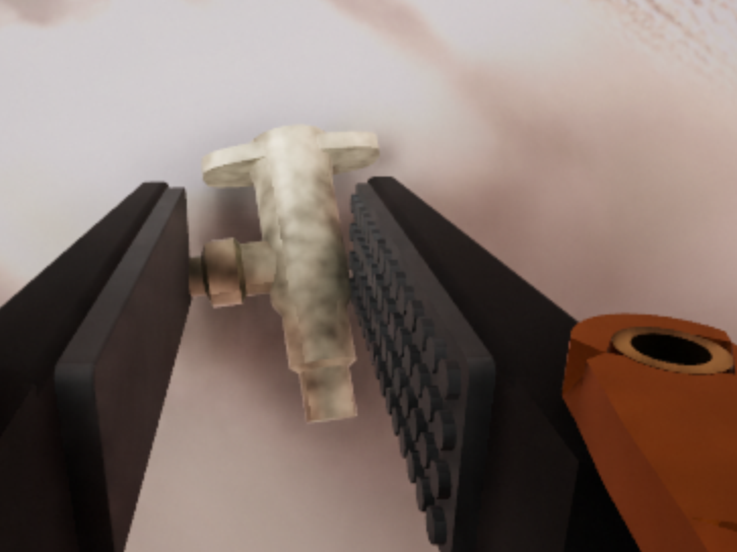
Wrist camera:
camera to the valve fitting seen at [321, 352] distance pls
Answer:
10.3 centimeters
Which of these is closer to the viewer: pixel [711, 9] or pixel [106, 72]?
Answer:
pixel [106, 72]
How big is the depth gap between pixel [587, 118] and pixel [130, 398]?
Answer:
9.0 centimeters
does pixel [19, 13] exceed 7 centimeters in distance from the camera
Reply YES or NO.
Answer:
YES
